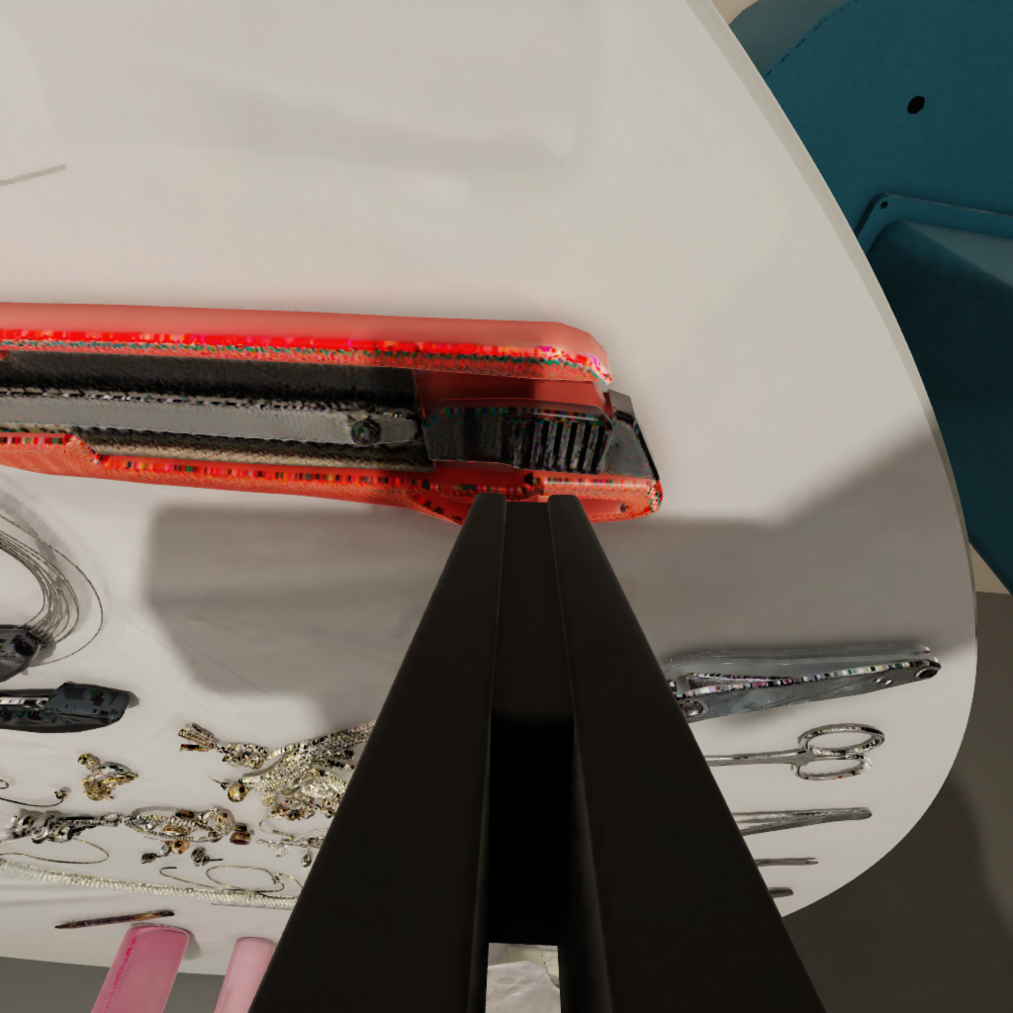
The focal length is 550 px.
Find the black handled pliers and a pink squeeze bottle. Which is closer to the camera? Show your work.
Black handled pliers: pixel (80, 710), depth ~ 18.2 cm
Pink squeeze bottle: pixel (123, 986), depth ~ 43.8 cm
Compare the depths: 18.2 < 43.8
Closer to the camera: black handled pliers
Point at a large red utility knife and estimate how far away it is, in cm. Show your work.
Position in the image: (218, 408)
Endpoints: (327, 498), (335, 312)
Span in pixels = sqrt((335 - 327)**2 + (498 - 312)**2) = 186 px
Actual span ~ 3.5 cm
Depth = focal length * actual span / span in pixels = 550 * 3.5 / 186 = 10.3 cm
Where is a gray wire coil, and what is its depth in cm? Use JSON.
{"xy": [28, 564], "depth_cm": 13.7}
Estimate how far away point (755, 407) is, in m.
0.107
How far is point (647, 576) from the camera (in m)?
0.143
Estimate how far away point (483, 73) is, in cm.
7.4
